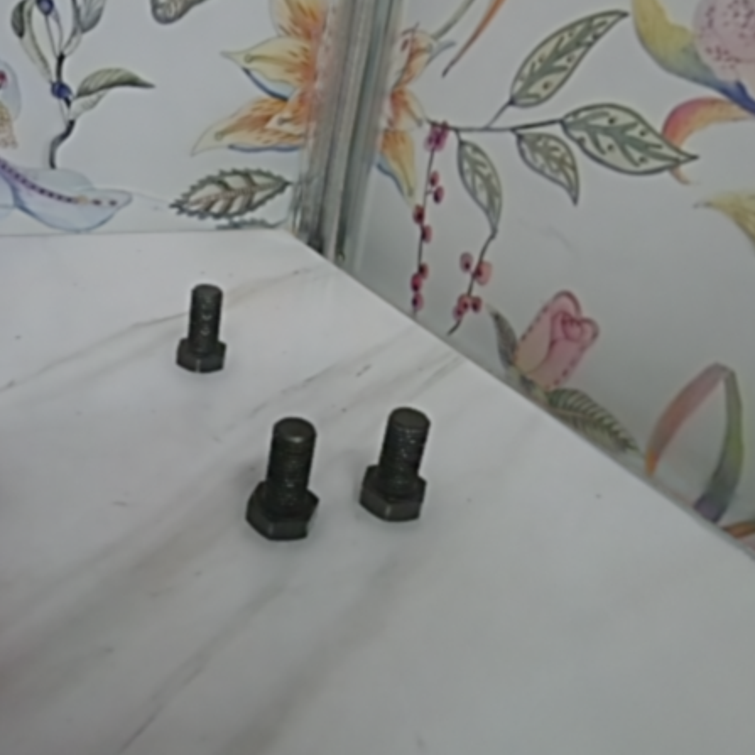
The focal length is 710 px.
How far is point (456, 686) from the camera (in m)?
0.203
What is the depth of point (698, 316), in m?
0.374
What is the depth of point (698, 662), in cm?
22.5
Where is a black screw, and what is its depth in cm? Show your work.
Position in the image: (289, 504)
Edge pixels: (271, 540), (310, 423)
Size in the image = sqrt((310 - 271)**2 + (540 - 423)**2) = 123 px
Real size ~ 4.2 cm
Distance from the camera = focal length * real size / size in the image = 710 * 4.2 / 123 = 24.2 cm
